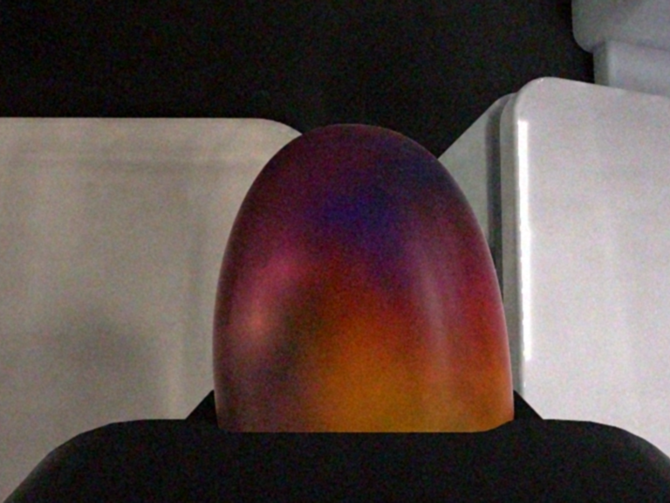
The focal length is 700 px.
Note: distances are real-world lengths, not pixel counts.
[request] Straight-line distance, the spot at x=652, y=295 to the spot at x=20, y=387? Round it.
[reply] 22 cm
[request] Let me know the depth of the spot at x=331, y=403. Round it.
[reply] 13 cm
[request] If I drew a straight line from the spot at x=258, y=341 to the spot at x=284, y=204, how long would it be? Round it.
[reply] 3 cm
